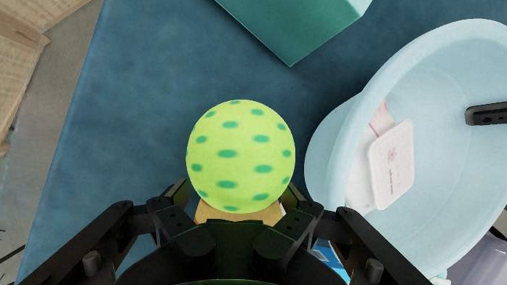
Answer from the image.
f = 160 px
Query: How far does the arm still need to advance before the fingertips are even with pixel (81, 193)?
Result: approximately 1.3 cm
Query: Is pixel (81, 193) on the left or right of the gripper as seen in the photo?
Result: left
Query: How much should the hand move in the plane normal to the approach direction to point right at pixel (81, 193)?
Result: 16.4 cm to the left, 1.3 cm down
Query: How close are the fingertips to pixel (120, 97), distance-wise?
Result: approximately 14.5 cm
